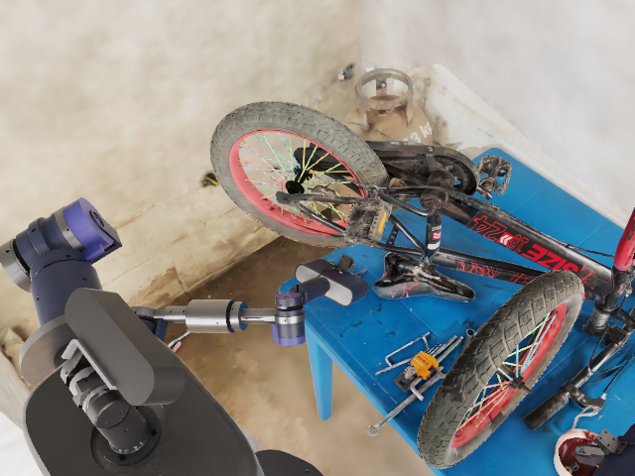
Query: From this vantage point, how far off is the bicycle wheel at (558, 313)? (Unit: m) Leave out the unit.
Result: 1.18
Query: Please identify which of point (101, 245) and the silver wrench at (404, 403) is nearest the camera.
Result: point (101, 245)
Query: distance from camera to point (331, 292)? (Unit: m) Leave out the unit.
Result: 1.40
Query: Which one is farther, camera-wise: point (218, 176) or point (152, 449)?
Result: point (218, 176)
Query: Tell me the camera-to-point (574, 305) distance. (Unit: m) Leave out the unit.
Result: 1.15
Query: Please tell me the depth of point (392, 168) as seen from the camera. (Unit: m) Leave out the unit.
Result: 1.32
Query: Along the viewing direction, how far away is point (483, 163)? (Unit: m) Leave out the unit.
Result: 1.37
